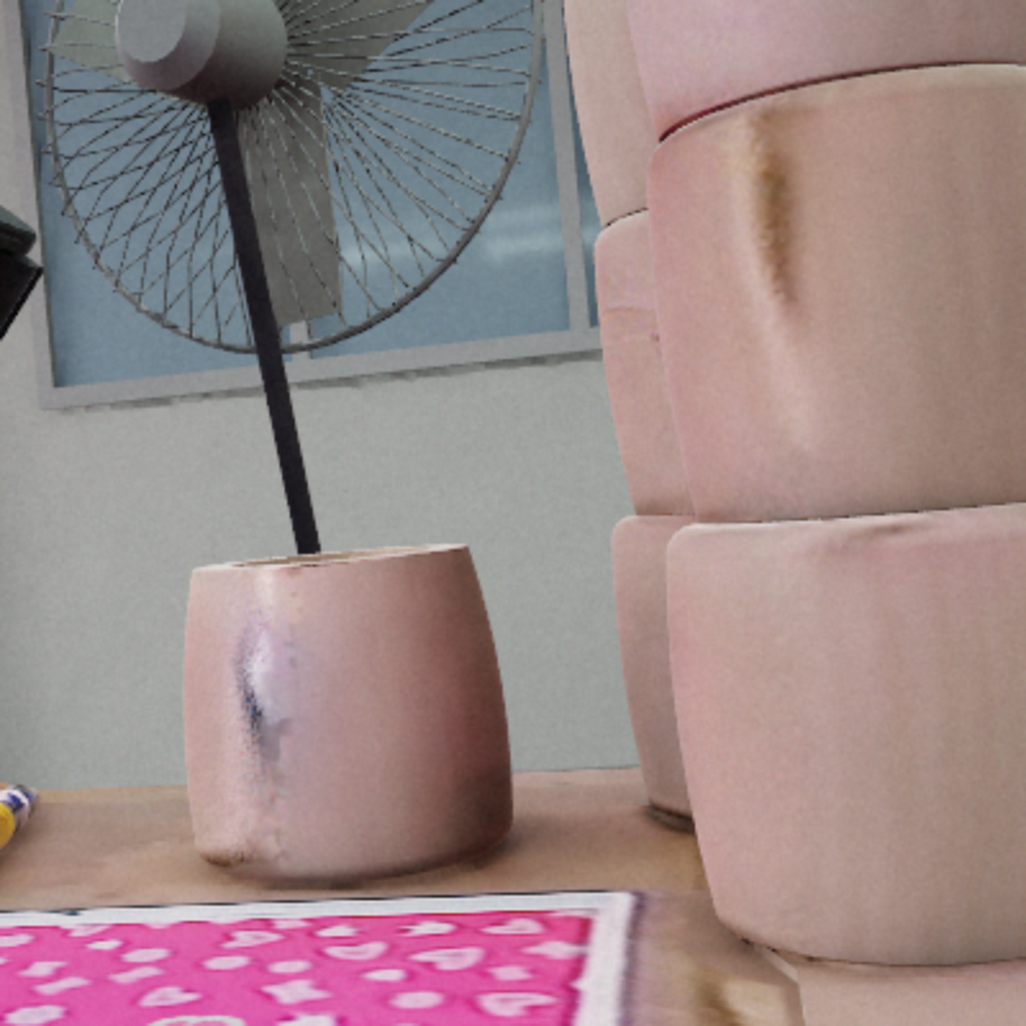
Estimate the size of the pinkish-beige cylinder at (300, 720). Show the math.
True span ≈ 13.5 cm
Opposite edges: (185, 730), (504, 703)
Span in the image = √((504 − 185)² + (730 − 703)²) = 320 px
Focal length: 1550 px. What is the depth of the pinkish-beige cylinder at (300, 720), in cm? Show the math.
Distance from the camera = focal length × true span ÷ span in the image = 1550 × 13.5 ÷ 320 = 65.4 cm
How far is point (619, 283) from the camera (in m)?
0.665
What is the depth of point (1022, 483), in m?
0.454
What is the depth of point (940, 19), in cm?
45.0
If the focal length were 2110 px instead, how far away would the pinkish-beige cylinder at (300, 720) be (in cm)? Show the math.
Distance from the camera = focal length × true span ÷ span in the image = 2110 × 13.5 ÷ 320 = 89.0 cm
